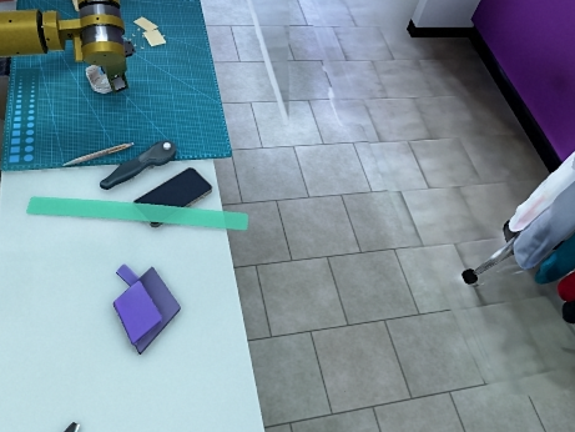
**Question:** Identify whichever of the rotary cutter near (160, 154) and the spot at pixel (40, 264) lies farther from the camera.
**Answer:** The rotary cutter near (160, 154).

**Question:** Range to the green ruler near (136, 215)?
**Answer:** 105.7 cm.

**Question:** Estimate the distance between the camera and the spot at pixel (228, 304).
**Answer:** 100.4 cm.

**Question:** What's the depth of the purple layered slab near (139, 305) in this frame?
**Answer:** 94.7 cm.

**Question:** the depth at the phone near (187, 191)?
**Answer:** 111.0 cm.

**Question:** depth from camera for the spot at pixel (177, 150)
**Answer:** 117.3 cm.

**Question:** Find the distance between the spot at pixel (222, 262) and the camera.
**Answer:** 104.7 cm.

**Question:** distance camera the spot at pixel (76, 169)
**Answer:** 110.8 cm.

